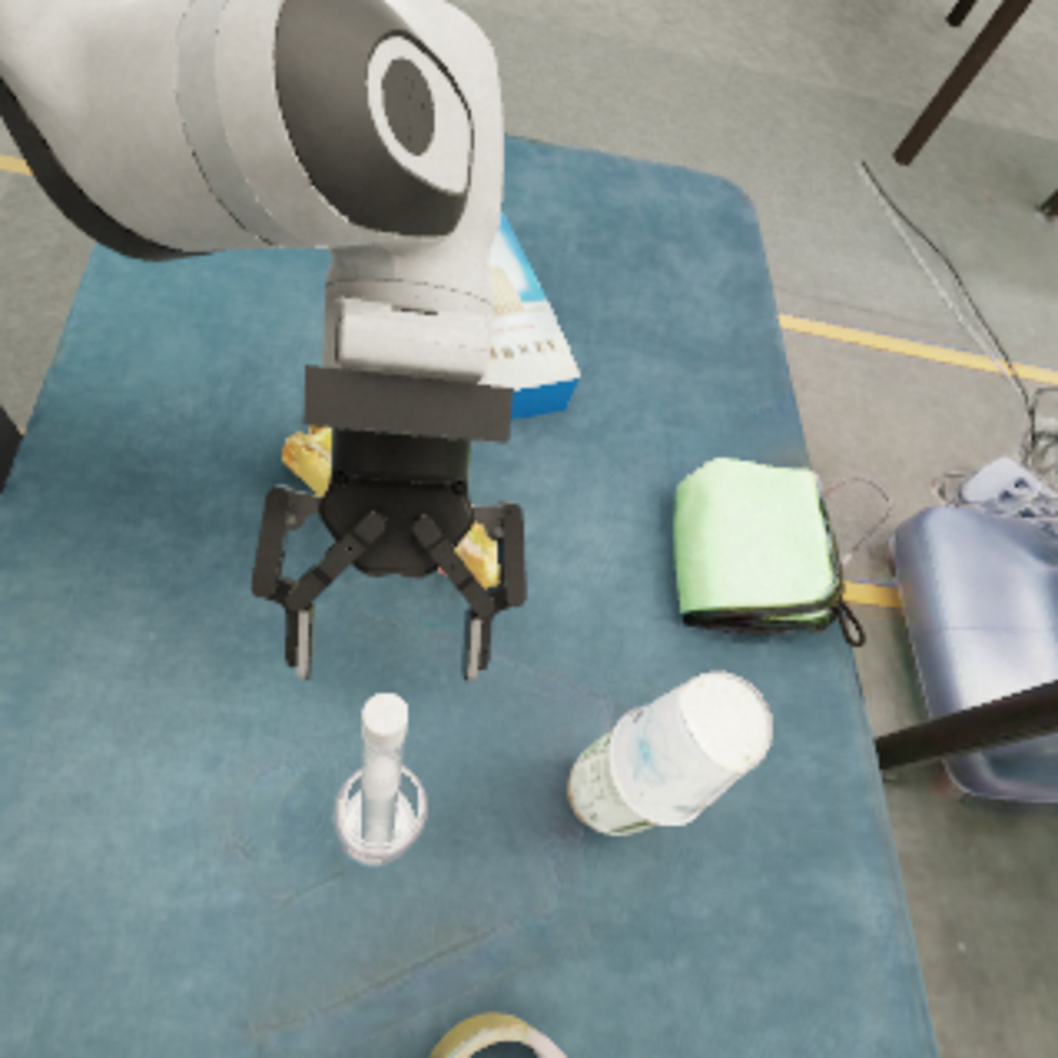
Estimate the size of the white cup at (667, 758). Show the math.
Actual span ~ 10.4 cm
Edges: (621, 798), (754, 686)
Span in pixels = sqrt((754 - 621)**2 + (798 - 686)**2) = 174 px
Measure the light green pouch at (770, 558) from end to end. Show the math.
Actual span ~ 15.9 cm
Edges: (763, 633), (780, 467)
Span in pixels = sqrt((780 - 763)**2 + (633 - 467)**2) = 167 px
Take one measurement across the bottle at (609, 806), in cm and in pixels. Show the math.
Actual span ~ 5.9 cm
Edges: (582, 753), (625, 835)
Span in pixels = sqrt((625 - 582)**2 + (835 - 753)**2) = 93 px
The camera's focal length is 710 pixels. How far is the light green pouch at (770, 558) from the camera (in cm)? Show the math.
Distance = focal length * actual span / span in pixels = 710 * 15.9 / 167 = 67.6 cm
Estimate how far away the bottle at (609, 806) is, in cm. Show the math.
Distance = focal length * actual span / span in pixels = 710 * 5.9 / 93 = 45.0 cm
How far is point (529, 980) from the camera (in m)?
0.485
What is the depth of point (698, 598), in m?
0.626
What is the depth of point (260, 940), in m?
0.460
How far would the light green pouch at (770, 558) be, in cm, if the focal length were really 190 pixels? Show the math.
Distance = focal length * actual span / span in pixels = 190 * 15.9 / 167 = 18.1 cm
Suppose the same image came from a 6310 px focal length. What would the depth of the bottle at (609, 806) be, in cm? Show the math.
Distance = focal length * actual span / span in pixels = 6310 * 5.9 / 93 = 400.3 cm
